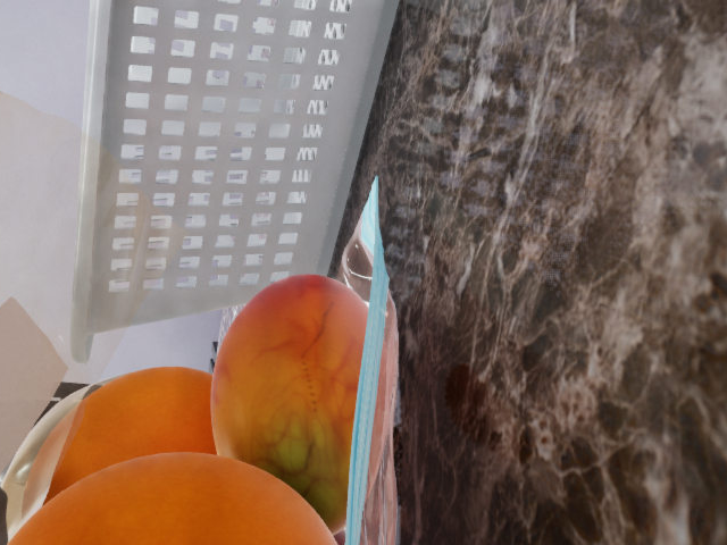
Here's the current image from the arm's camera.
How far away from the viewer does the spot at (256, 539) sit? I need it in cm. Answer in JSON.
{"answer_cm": 15.4}
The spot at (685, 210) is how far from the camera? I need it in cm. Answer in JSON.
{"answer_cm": 14.1}
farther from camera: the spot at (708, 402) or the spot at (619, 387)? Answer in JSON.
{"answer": "spot at (619, 387)"}
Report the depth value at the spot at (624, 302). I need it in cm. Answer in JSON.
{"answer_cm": 15.6}
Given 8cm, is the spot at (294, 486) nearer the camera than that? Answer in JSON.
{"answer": false}
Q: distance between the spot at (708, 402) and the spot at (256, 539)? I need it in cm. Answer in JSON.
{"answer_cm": 7.8}
